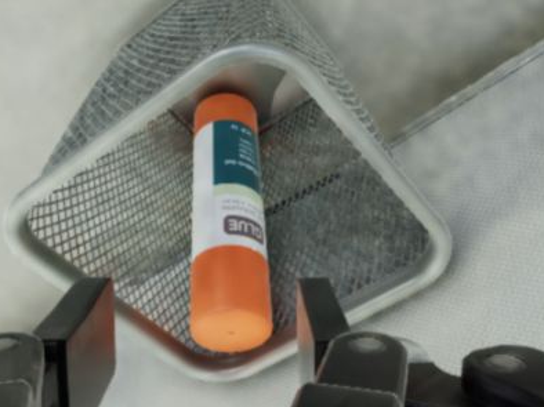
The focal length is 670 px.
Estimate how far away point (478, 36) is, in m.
0.260
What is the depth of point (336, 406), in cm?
7.2
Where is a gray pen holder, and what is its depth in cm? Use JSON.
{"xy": [200, 61], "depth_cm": 15.2}
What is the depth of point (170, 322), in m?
0.259
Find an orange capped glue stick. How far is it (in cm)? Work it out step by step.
Position in the image: (228, 126)
Edges: (193, 178), (260, 176)
Size in the image = √((260 - 193)² + (178 - 176)²) = 67 px
True size ≈ 2.5 cm
Depth = focal length · true size / size in the image = 670 · 2.5 / 67 = 25.0 cm
